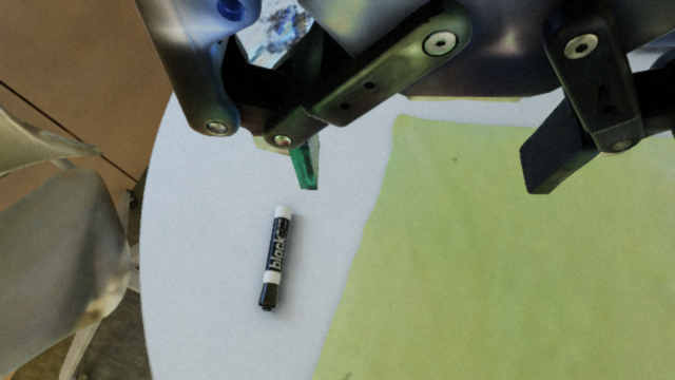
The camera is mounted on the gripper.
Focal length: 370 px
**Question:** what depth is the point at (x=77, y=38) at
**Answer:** 121.6 cm.

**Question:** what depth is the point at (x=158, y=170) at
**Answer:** 54.5 cm.

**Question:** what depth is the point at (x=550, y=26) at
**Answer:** 7.0 cm.

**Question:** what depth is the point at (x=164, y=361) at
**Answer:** 40.5 cm.

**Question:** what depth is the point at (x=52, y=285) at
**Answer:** 78.6 cm.

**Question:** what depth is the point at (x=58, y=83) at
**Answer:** 119.1 cm.

